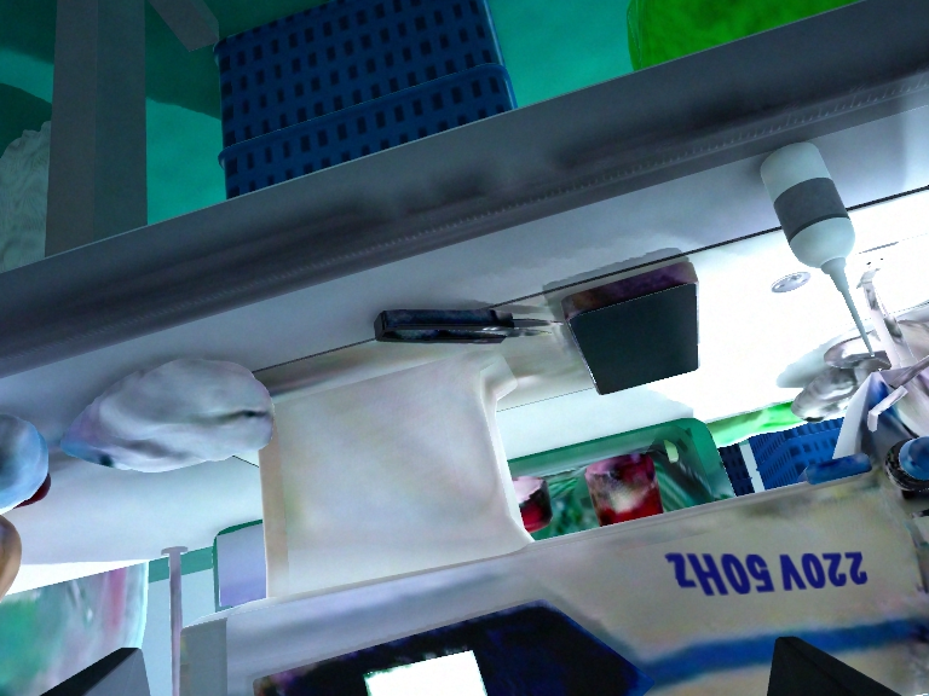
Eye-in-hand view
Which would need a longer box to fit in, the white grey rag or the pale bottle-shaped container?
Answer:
The white grey rag
